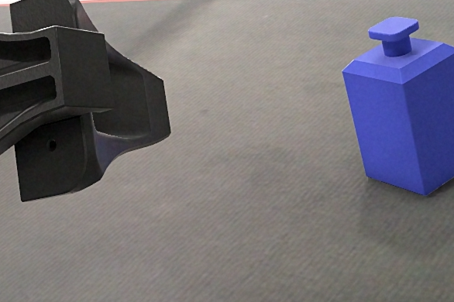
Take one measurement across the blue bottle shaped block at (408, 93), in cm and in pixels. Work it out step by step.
True span ≈ 9.7 cm
Edges: (391, 17), (431, 192)
Apparent span = √((431 - 391)² + (192 - 17)²) = 180 px
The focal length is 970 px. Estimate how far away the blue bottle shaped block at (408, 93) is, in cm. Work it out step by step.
Distance from the camera = focal length × true span / apparent span = 970 × 9.7 / 180 = 52.3 cm
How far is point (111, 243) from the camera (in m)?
0.58
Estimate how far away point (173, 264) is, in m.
0.54
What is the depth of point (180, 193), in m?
0.61
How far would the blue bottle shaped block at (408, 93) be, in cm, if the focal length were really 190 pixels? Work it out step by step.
Distance from the camera = focal length × true span / apparent span = 190 × 9.7 / 180 = 10.2 cm
